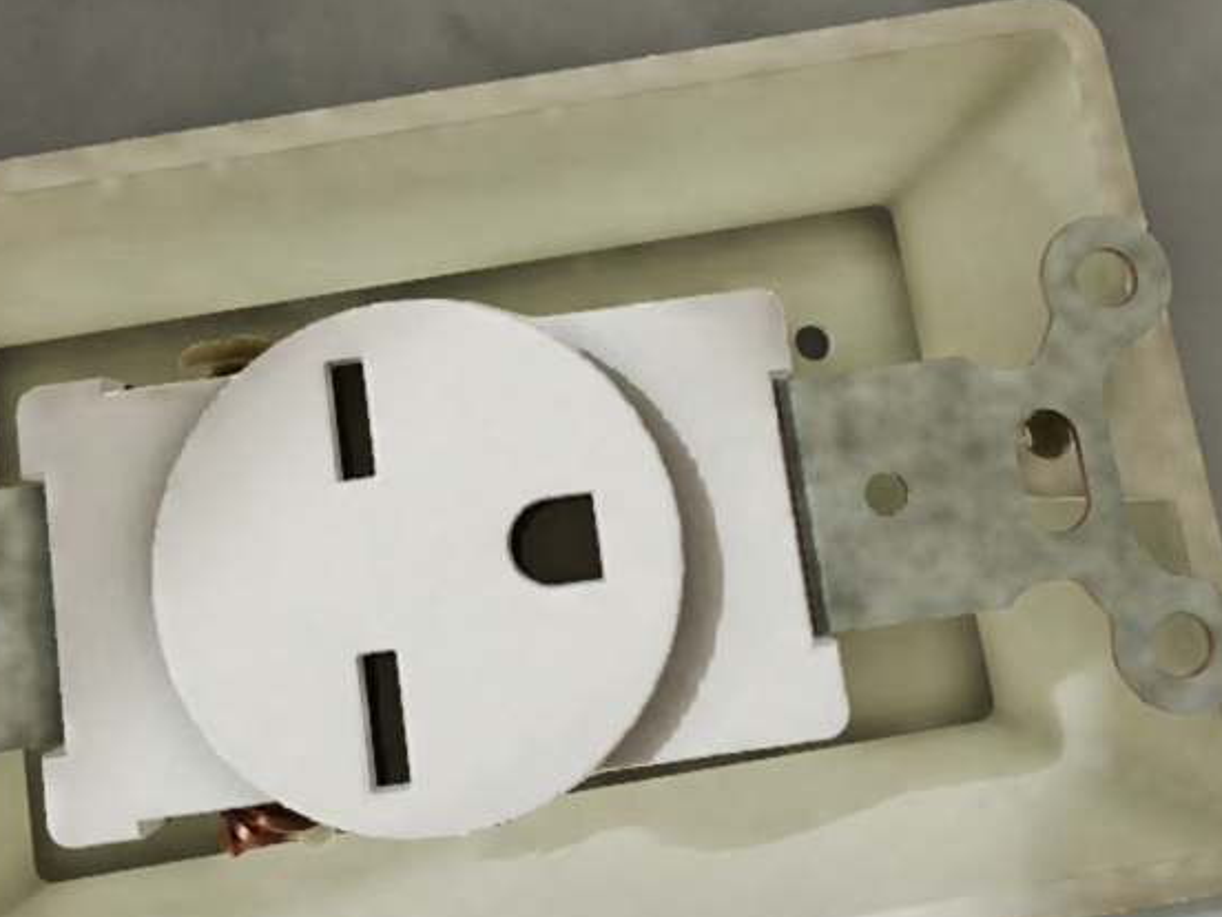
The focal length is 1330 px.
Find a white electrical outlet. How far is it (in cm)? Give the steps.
Position in the image: (388, 486)
Opposite edges: (362, 308), (435, 839)
Size in pixels = √((435 - 362)² + (839 - 308)²) = 536 px
Physical size ≈ 3.2 cm
Depth = focal length · physical size / size in pixels = 1330 · 3.2 / 536 = 7.9 cm
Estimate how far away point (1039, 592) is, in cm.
11.4
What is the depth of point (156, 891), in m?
0.119
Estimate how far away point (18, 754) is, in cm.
12.9
